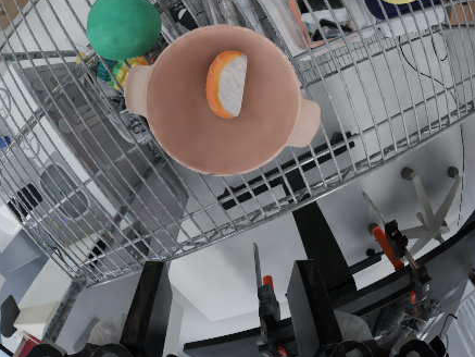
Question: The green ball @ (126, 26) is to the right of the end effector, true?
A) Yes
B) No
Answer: B

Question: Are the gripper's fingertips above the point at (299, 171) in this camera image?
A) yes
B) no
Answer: B

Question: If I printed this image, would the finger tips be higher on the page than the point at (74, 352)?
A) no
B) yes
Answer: B

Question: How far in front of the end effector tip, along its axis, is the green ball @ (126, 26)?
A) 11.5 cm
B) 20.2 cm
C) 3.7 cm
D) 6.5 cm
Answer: A

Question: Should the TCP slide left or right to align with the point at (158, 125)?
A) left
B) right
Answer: A

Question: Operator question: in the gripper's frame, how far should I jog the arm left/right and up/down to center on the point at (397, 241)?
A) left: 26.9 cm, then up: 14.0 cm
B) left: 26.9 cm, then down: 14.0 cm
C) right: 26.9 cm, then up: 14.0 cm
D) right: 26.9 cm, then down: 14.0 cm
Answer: D

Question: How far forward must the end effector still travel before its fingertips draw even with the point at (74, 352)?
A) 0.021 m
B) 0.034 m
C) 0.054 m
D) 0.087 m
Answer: D

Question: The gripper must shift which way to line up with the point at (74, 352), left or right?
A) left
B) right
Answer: A

